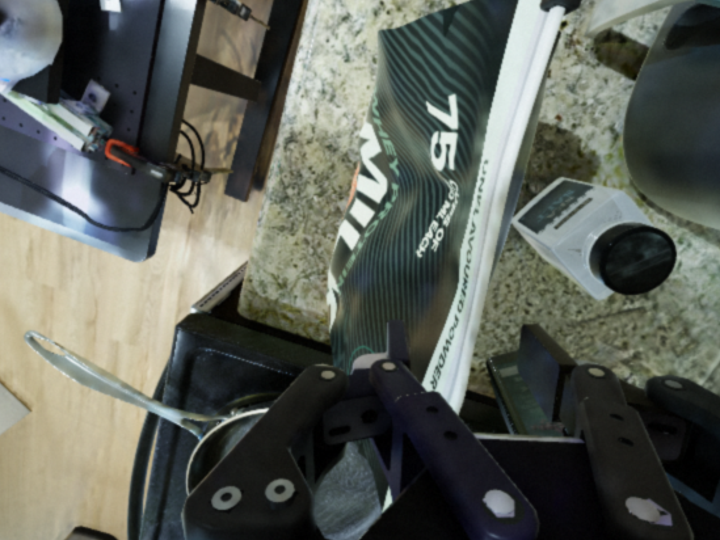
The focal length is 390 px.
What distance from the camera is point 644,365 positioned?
50.2cm

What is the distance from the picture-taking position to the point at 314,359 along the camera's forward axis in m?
0.498

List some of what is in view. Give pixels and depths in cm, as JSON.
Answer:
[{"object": "black frying pan", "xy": [197, 464], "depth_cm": 49.1}, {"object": "small white container", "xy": [573, 211], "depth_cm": 35.0}]

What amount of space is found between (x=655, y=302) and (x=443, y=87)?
1.455 ft

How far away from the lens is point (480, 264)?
146 mm

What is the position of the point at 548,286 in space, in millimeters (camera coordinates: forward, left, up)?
(480, -231, -20)

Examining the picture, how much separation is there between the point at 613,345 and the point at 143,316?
163.4cm

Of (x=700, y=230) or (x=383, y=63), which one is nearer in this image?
(x=383, y=63)

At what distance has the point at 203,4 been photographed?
53.2 cm

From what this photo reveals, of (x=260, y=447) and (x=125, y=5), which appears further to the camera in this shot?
(x=125, y=5)

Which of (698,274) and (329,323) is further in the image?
(698,274)

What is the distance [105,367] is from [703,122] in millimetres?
2018

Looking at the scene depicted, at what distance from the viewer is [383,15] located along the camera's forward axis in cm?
40.5

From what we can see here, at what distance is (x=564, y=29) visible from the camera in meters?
0.397

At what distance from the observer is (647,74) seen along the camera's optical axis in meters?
0.357

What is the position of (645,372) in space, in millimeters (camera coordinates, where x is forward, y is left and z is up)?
(505, -370, -134)

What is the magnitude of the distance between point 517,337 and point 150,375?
5.450ft

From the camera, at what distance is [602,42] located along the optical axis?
0.398 m
